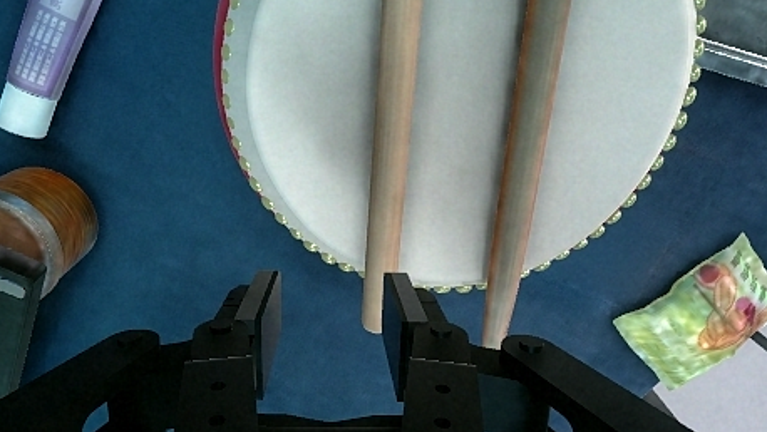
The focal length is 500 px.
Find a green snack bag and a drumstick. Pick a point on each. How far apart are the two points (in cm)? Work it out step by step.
Green snack bag: at (704, 334), depth ≈ 37.0 cm
Drumstick: at (543, 10), depth ≈ 18.9 cm
Gap across the image ≈ 25.2 cm
Depth gap = 37.0 − 18.9 = 18.1 cm
Distance = √(gap across the image² + depth gap²) = √(25.2² + 18.1²) = 31.0 cm
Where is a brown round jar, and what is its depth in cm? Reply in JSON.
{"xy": [76, 206], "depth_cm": 35.2}
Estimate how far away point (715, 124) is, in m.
0.34
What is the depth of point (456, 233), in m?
0.24
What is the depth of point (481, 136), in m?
0.22
